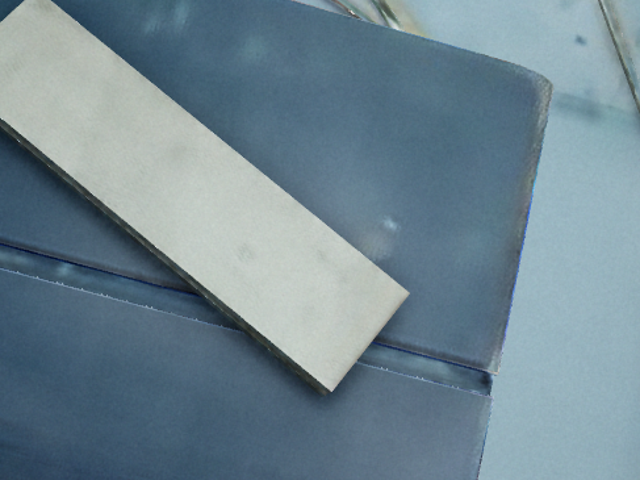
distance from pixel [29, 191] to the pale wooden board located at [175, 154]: 8.4 cm
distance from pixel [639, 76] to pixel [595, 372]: 49.7 cm
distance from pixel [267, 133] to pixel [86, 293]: 12.7 cm
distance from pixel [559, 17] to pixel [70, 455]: 119.8 cm
